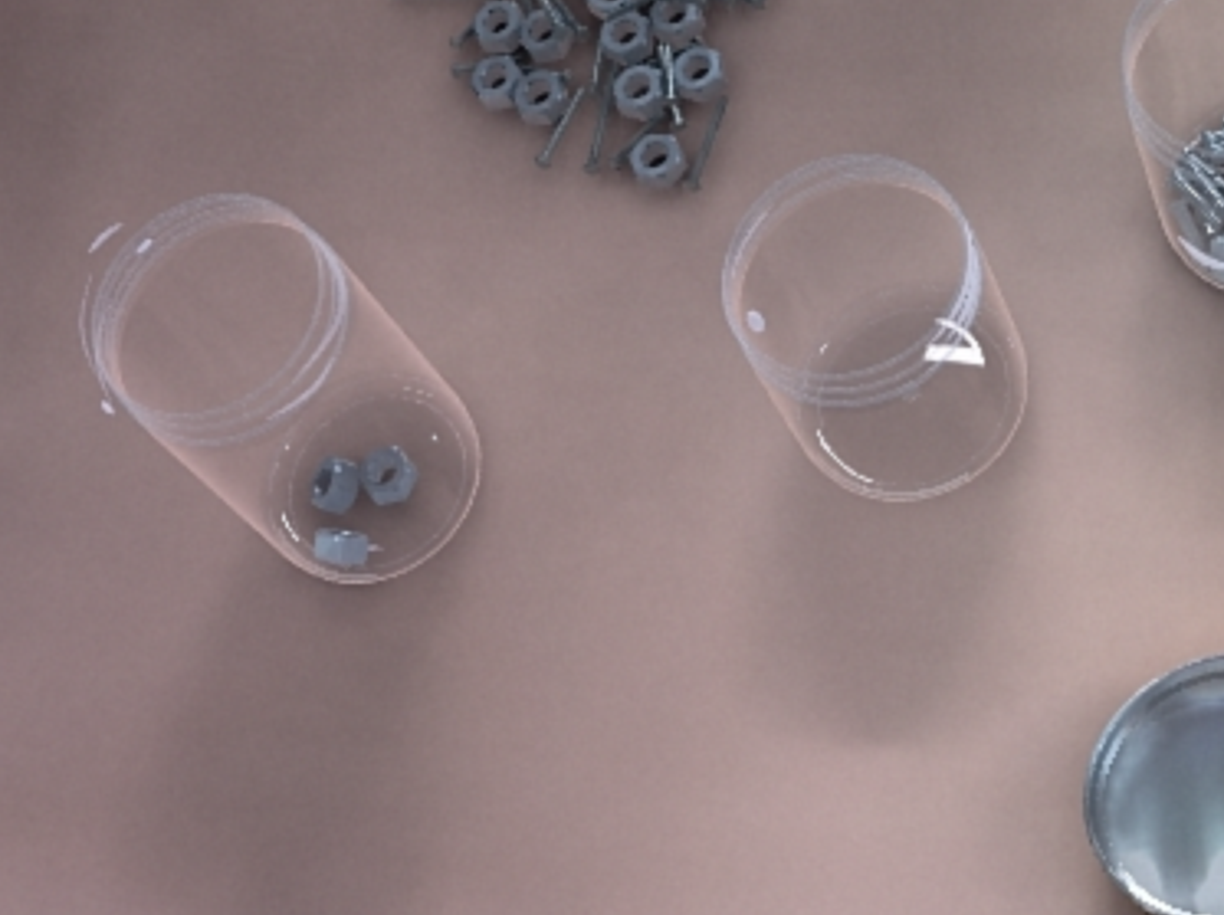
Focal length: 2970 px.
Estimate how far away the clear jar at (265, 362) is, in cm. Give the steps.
True size ~ 15.2 cm
Opposite edges: (128, 239), (455, 534)
Size in pixels = sqrt((455 - 128)**2 + (534 - 239)**2) = 440 px
Depth = focal length * true size / size in pixels = 2970 * 15.2 / 440 = 102.6 cm
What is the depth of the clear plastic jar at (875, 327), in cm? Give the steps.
True size ~ 11.7 cm
Opposite edges: (797, 170), (956, 488)
Size in pixels = sqrt((956 - 797)**2 + (488 - 170)**2) = 356 px
Depth = focal length * true size / size in pixels = 2970 * 11.7 / 356 = 97.6 cm
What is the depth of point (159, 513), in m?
1.065
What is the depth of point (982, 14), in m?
1.059
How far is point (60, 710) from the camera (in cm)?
104.4
